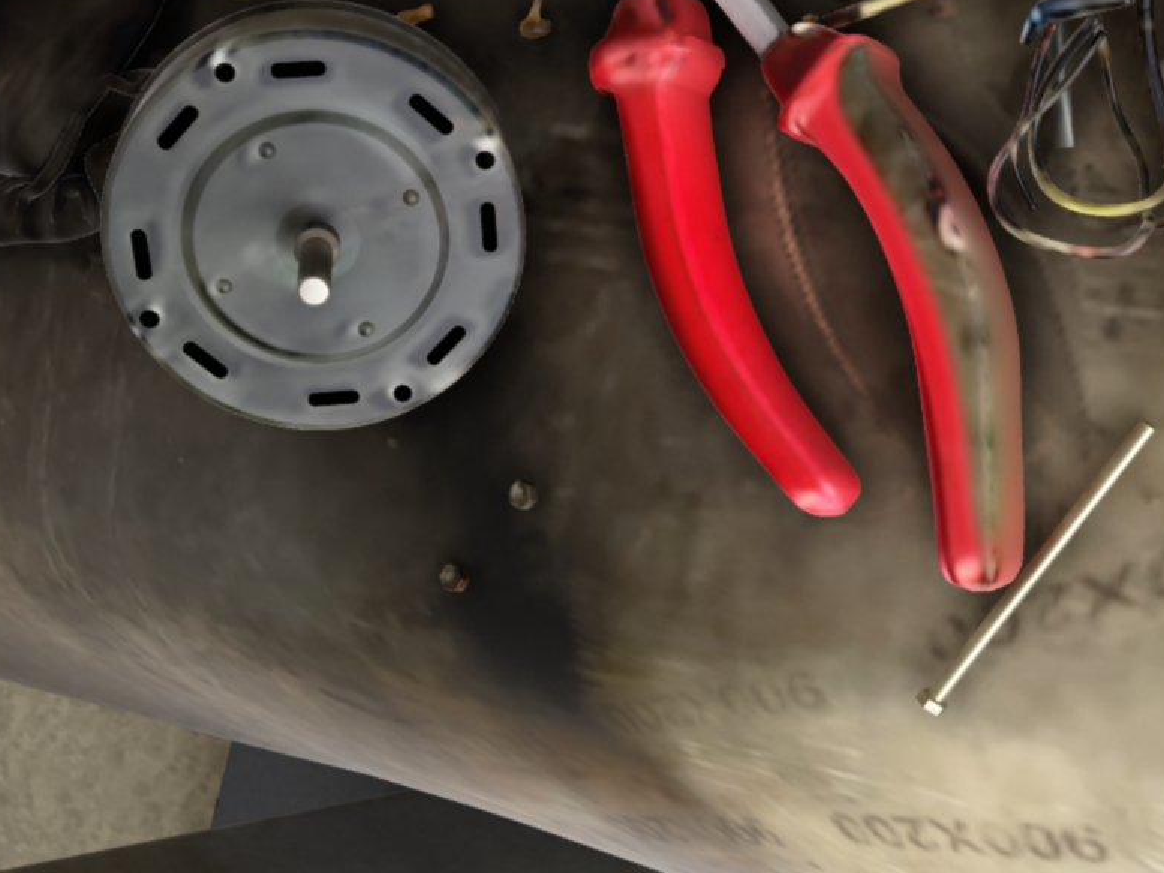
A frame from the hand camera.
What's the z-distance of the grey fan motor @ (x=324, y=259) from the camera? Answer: 37.0 cm
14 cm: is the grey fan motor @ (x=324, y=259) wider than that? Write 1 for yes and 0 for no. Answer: 0
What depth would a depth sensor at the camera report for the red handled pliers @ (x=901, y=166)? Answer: 35.3 cm
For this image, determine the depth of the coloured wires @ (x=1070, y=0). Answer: 33.5 cm
